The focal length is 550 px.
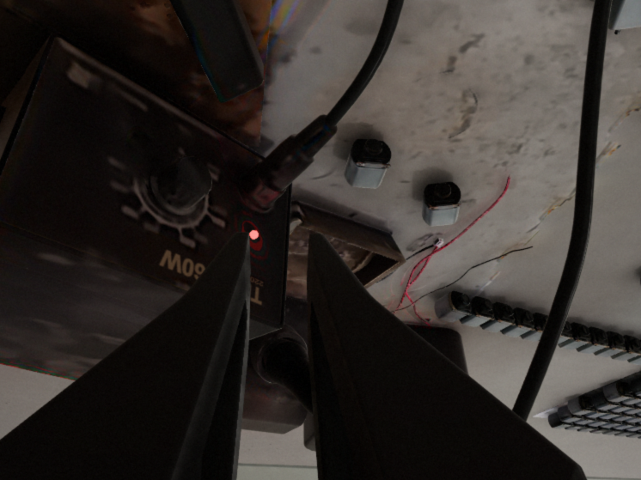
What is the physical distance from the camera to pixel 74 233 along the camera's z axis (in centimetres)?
17.1

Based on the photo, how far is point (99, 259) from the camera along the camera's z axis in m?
0.173

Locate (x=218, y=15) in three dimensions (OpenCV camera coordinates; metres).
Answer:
(-0.035, -0.076, 0.185)

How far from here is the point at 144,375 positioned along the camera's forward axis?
6.3cm

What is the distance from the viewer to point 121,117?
0.654 ft

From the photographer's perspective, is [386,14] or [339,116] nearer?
[386,14]

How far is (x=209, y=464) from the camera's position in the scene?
0.096 m

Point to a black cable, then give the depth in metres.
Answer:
(584, 172), 0.174 metres

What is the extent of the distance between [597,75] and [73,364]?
0.255m

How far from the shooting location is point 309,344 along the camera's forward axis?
0.113 meters

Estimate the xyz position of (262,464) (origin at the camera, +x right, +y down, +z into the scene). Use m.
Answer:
(-0.087, 0.337, 0.819)

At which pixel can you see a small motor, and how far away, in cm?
(438, 204), 27.9 cm

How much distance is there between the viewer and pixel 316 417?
0.104 metres

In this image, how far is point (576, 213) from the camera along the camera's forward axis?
174mm

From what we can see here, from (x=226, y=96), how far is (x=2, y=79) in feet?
0.311

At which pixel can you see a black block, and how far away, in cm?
[224, 47], 19.4 cm

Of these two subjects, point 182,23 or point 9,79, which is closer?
point 182,23

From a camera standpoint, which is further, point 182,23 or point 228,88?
point 228,88

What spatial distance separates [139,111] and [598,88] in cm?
16.1

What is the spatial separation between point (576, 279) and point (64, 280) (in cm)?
16.7
